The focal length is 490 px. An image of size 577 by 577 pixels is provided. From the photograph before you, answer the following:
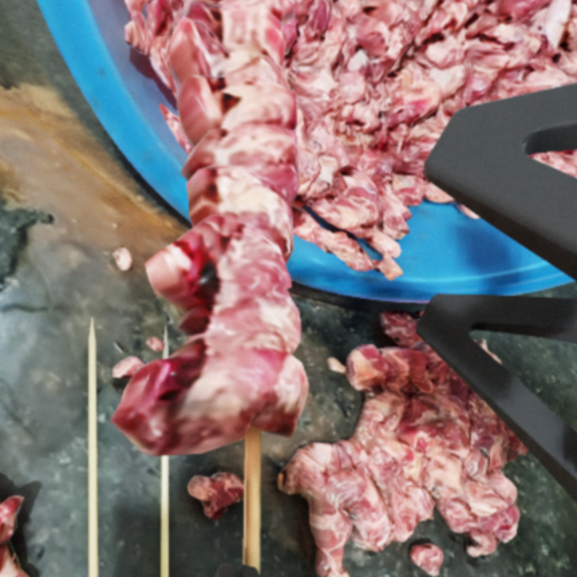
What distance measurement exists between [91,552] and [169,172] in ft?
0.711

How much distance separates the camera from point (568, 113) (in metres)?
0.095

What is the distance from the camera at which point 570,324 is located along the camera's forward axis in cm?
15.9

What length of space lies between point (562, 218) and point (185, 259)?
0.084 meters

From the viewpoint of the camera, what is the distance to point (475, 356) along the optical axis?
15.8 centimetres

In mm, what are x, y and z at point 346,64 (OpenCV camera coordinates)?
(38, -169, 445)

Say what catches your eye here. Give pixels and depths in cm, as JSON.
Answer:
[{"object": "meat skewer", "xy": [226, 340], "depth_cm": 12.5}]

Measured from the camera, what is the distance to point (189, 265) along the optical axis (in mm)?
133

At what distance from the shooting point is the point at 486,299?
16.7cm

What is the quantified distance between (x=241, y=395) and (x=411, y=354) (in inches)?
10.56

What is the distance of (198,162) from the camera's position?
0.520 ft

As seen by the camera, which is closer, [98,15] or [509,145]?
[509,145]

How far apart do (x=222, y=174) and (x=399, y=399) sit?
9.74 inches

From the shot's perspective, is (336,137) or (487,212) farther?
(336,137)

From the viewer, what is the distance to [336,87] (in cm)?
42.8

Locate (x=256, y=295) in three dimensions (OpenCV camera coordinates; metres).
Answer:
(-0.010, 0.004, 0.132)

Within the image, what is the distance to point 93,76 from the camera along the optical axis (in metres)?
0.268
